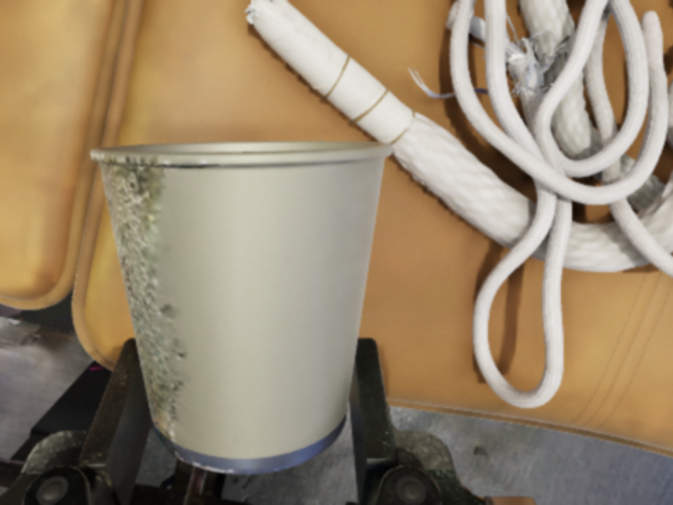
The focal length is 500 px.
How far does the tangled white cord at [557, 215] lie from the point of view of this shot (cm)? Answer: 18.7
Estimate the distance between the camera and the grey cup at [212, 306]. Use cm. Answer: 9.6
Going by depth from the camera, is the point at [526, 415] the nearer one relative to the thick white rope at [327, 76]? Answer: nope
Where along the depth axis is the point at [222, 34], counting from the camera (cm)? Answer: 15.8
Looking at this photo, what's the depth of the point at [331, 293] (cm)? Answer: 10.4
The point at [417, 244] vs the point at [668, 453]: is the first one nearer the camera? Answer: yep
Quick one: the point at [276, 149] or the point at [453, 275], which is farther out from the camera? Answer: point at [453, 275]
